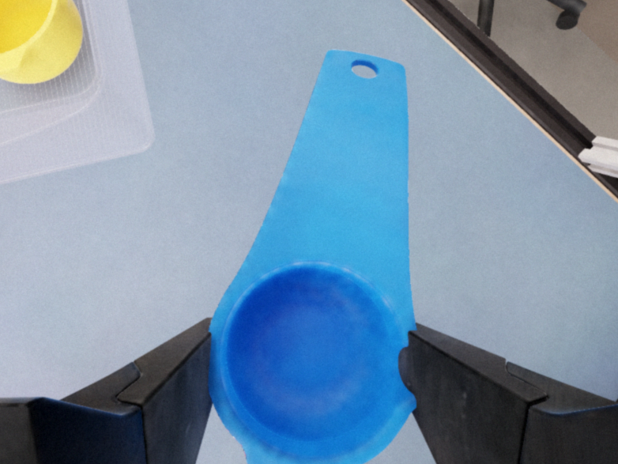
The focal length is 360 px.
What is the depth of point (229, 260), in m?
0.220
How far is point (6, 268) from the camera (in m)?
0.219
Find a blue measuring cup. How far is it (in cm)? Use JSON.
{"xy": [292, 348], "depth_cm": 11.5}
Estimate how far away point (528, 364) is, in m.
0.214
